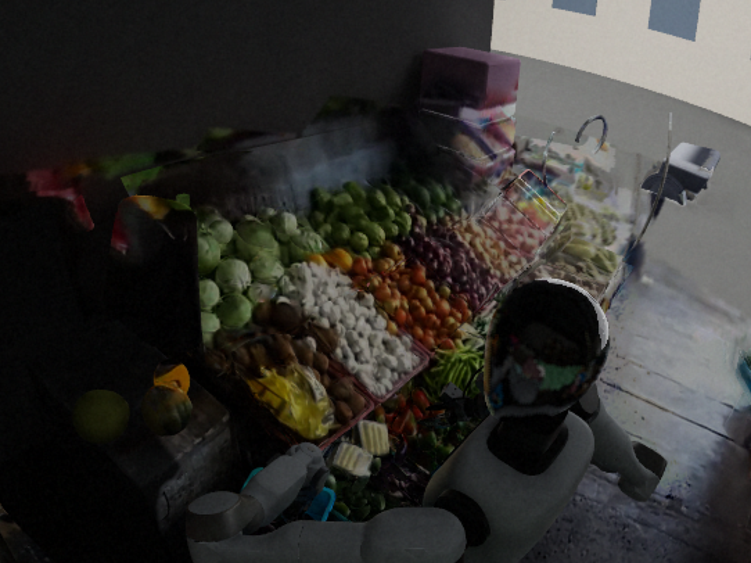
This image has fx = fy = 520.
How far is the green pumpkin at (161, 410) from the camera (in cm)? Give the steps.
True size ≈ 13.0 cm
Edges: (141, 410), (191, 410)
Size in the image = 191 − 141 = 50 px
Depth = focal length × true size ÷ size in the image = 520 × 13.0 ÷ 50 = 135.2 cm
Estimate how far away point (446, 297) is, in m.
1.97
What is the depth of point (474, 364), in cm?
170.3
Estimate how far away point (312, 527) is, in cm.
72.2
